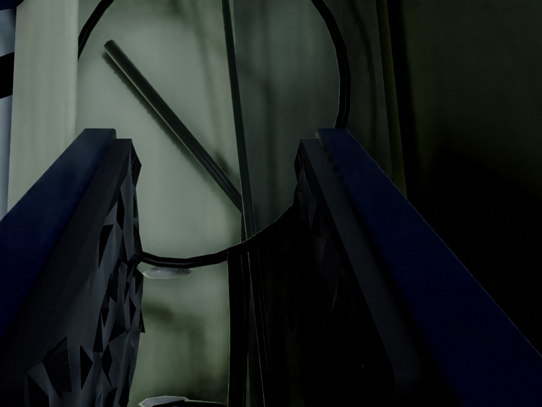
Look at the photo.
(1) How far is the surface at [440, 188] from the surface at [82, 35]? Report lengths in inches.
Solution: 2.5 inches.
(2) Report the depth value at the surface at [196, 259]. Report lengths in inches.
Solution: 4.2 inches.
(3) Between the surface at [370, 194] and the surface at [504, 231], how far is it? Report lengths in inches.
Solution: 1.7 inches.
